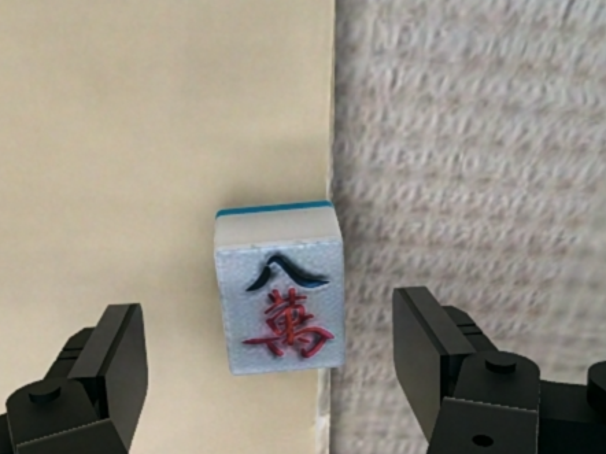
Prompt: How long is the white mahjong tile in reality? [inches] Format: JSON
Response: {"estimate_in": 1.8}

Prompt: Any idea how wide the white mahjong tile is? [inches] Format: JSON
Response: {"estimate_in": 1.2}

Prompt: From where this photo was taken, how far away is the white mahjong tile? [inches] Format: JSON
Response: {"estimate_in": 6.9}

